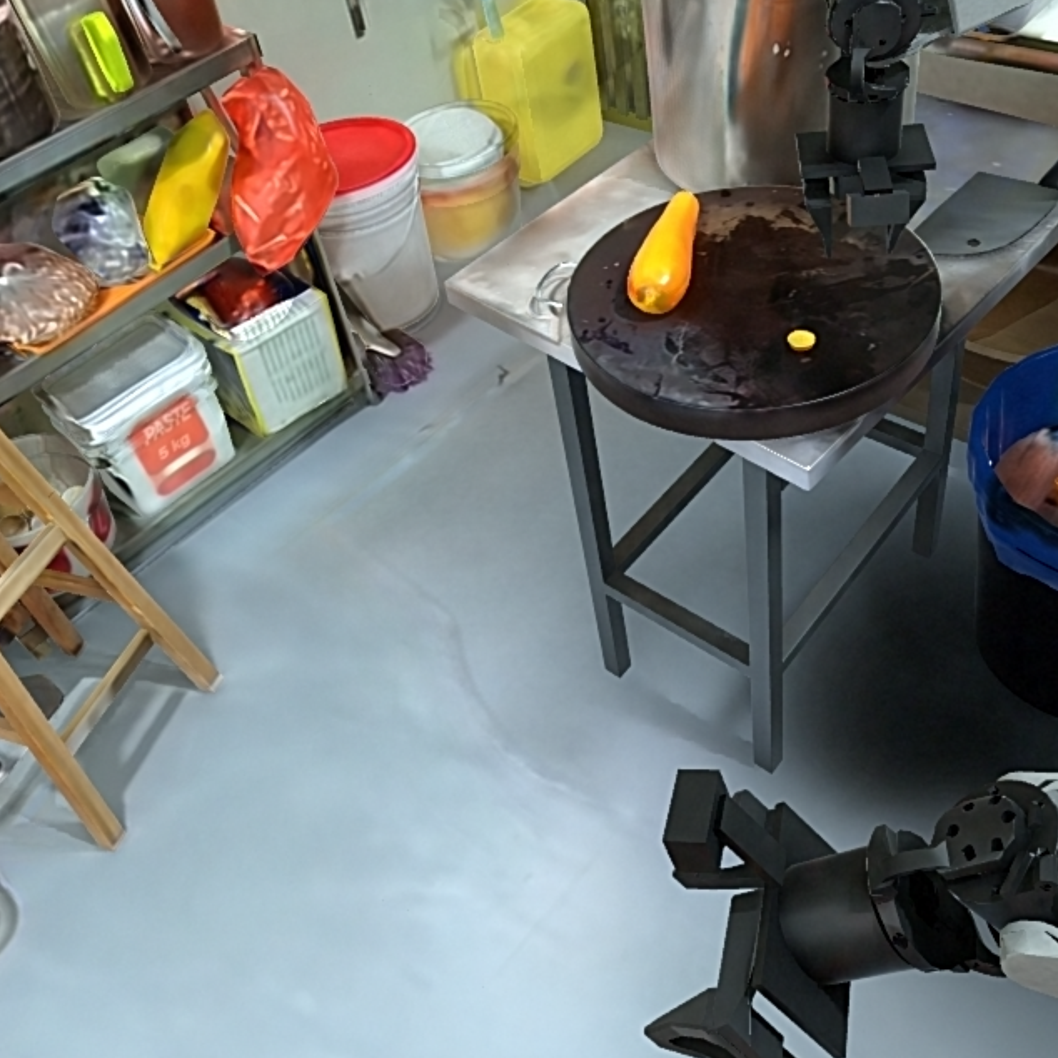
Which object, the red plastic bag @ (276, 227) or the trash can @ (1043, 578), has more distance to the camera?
red plastic bag
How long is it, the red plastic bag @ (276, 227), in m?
0.30
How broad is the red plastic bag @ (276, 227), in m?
0.16
